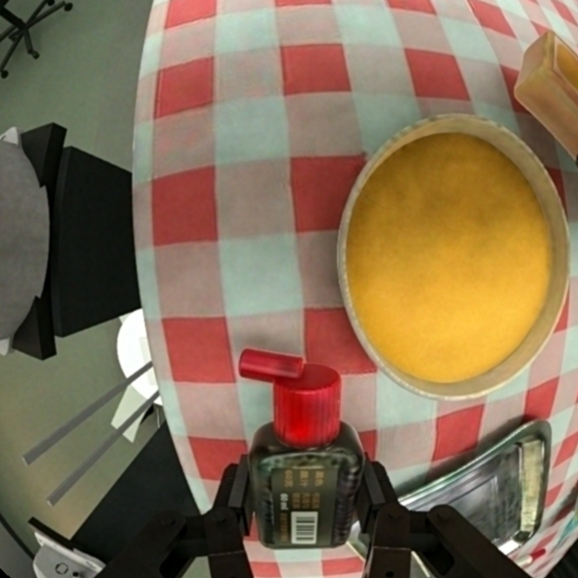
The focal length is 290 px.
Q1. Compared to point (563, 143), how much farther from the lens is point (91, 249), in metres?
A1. 0.093

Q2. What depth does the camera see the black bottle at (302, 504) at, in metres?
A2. 0.096

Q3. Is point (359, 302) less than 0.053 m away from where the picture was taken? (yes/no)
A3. No

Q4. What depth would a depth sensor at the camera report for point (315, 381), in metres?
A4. 0.097

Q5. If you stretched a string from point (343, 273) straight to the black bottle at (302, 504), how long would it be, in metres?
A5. 0.096

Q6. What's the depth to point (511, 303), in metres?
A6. 0.104

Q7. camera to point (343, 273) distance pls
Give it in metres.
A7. 0.093

